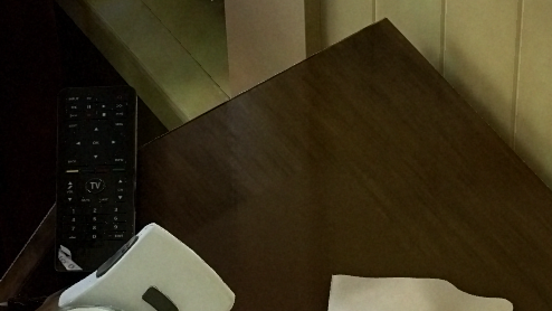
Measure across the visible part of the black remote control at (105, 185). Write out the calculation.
Real size ≈ 5.4 cm
Opposite edges: (55, 185), (136, 186)
Size in the image = √((136 - 55)² + (186 - 185)²) = 81 px
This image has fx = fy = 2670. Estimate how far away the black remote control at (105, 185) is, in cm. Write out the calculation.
Distance from the camera = focal length · real size / size in the image = 2670 · 5.4 / 81 = 178.0 cm
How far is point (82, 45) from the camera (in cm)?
260.1
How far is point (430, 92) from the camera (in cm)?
186.0
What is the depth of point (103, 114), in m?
1.817
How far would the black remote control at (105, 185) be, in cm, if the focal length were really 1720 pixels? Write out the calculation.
Distance from the camera = focal length · real size / size in the image = 1720 · 5.4 / 81 = 114.7 cm
